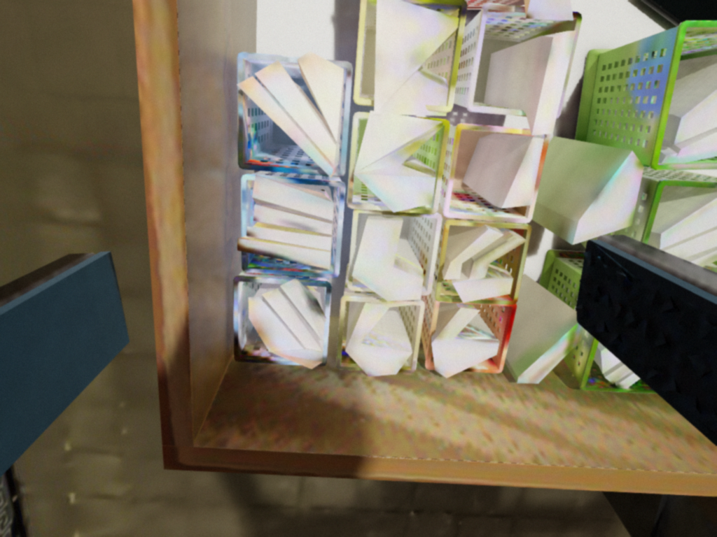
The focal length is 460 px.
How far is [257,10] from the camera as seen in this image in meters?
0.40

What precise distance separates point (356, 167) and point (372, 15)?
4.90 inches

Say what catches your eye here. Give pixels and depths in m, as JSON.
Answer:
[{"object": "paper slips", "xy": [501, 184], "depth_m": 0.359}, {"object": "green plastic basket", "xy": [612, 68], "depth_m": 0.386}]

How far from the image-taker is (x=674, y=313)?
0.223ft

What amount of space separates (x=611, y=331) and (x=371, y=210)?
0.28m

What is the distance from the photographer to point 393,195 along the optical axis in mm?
343

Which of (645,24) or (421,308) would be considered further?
(645,24)

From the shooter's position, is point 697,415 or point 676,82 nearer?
point 697,415

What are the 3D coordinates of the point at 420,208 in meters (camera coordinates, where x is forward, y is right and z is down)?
(0.358, 0.049, -0.047)

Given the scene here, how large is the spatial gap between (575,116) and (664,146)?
0.361ft

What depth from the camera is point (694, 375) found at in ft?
0.21

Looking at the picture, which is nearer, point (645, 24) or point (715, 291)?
point (715, 291)

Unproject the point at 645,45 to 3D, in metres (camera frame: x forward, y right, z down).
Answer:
(0.339, 0.213, -0.166)

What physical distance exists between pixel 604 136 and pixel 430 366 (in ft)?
0.84

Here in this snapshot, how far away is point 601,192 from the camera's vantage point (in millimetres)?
338

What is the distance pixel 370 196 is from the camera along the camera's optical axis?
0.38 meters

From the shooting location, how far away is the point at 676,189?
384 millimetres

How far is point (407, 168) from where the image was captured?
0.34m
